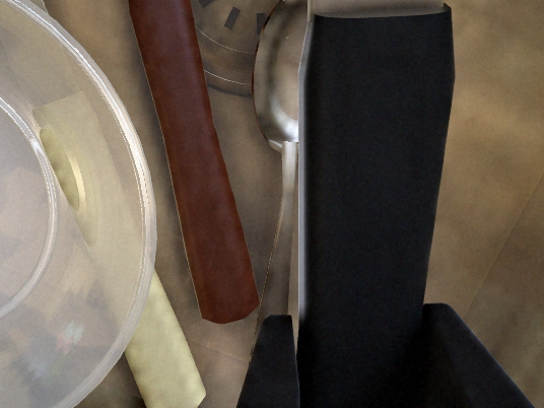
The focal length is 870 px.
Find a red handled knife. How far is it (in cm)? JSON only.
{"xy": [157, 26], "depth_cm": 22.2}
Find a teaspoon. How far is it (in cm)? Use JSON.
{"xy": [287, 13], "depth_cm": 23.1}
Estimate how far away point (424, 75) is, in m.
0.087
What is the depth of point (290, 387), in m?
0.092
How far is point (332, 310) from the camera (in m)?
0.099
